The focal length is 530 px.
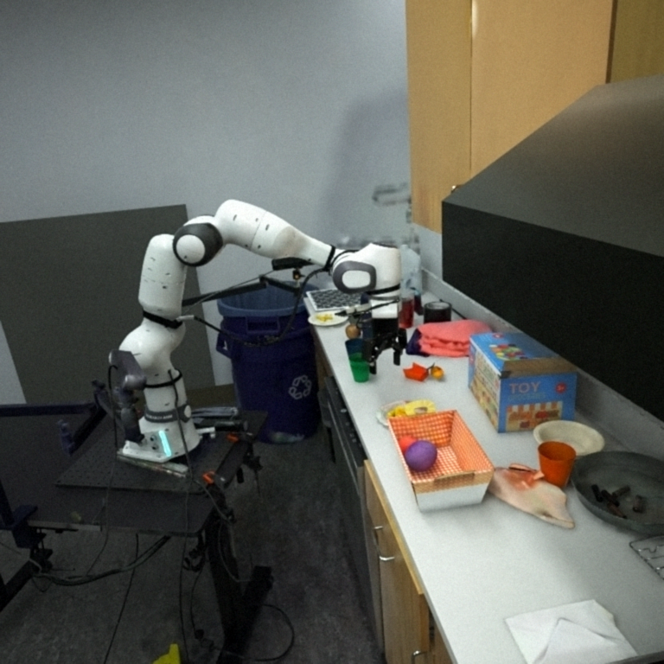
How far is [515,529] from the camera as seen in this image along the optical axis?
105.8 centimetres

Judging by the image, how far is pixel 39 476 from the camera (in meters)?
1.563

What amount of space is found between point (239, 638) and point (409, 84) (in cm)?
183.1

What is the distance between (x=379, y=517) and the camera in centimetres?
126.8

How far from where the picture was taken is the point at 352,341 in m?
1.913

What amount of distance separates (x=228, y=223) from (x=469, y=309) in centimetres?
121.4

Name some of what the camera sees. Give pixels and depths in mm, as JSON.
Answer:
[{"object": "basket", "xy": [476, 475], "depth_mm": 1082}, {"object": "orange cup", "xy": [555, 475], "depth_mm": 1146}, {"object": "white paper", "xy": [542, 641], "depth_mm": 824}]

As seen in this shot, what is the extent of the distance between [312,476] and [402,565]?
1.703 m

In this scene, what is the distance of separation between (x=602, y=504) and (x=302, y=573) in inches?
54.57

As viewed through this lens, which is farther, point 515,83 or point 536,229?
point 515,83

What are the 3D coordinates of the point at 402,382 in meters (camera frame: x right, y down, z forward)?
(0.230, 0.165, 1.723)

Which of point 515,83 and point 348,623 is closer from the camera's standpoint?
point 515,83

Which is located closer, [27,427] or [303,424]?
[27,427]

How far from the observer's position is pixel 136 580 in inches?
85.61

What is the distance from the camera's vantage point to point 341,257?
4.512ft

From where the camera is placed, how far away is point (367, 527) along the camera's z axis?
148.1cm

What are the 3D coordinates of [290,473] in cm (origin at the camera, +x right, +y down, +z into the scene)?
(-21.7, 74.8, 279.0)

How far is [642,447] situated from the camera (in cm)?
124.3
